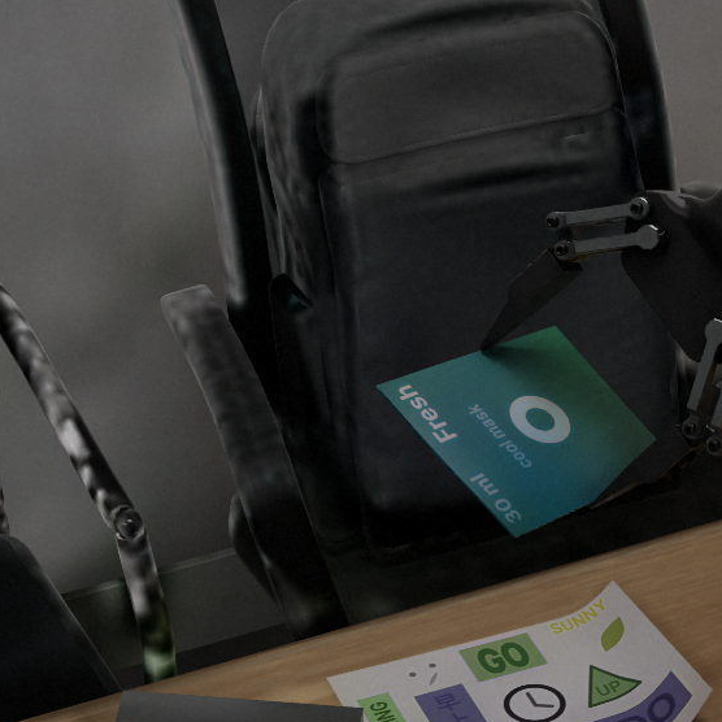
- straight-line distance the teal sachet at 548,453 to point 605,82 (m): 1.09
- straight-line distance point 34,359 to point 591,120 (m): 0.51
- straight-line distance point 251,266 to point 314,47 (m): 0.20
- straight-line distance point 681,618 to point 440,152 (m): 0.68
- the teal sachet at 548,453 camera distance (m): 1.24
- depth of point 681,618 (m): 1.67
- point 314,47 observed depth (m): 2.22
- point 440,152 camera distance (m): 2.25
